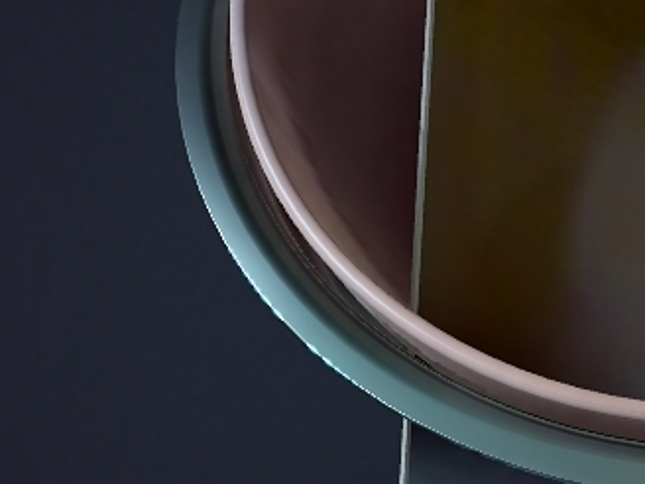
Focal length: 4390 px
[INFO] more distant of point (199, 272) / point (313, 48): point (199, 272)
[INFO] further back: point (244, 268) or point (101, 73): point (101, 73)
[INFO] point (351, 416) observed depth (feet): 4.9
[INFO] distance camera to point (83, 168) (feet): 5.1
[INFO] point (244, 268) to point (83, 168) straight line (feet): 3.6
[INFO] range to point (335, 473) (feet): 4.8
